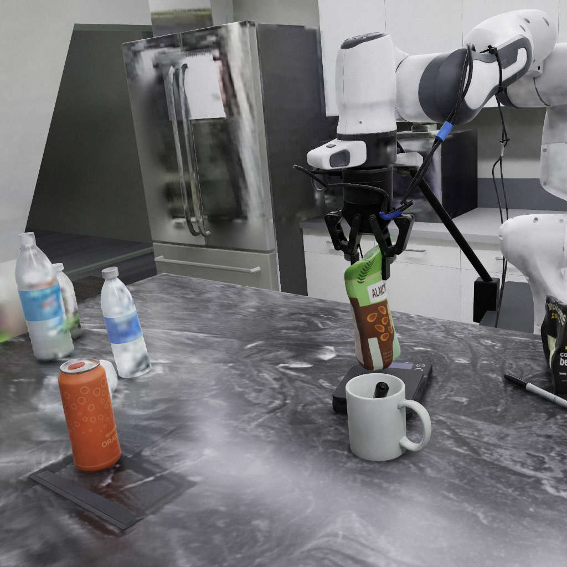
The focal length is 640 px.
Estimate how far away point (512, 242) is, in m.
1.290
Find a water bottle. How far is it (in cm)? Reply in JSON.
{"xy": [132, 344], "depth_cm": 120.7}
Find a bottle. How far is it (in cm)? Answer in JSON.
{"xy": [42, 317], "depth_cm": 130.2}
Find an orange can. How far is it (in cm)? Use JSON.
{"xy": [86, 381], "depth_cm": 86.8}
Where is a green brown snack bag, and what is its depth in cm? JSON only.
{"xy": [373, 307], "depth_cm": 98.1}
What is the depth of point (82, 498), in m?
0.853
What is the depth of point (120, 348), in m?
1.202
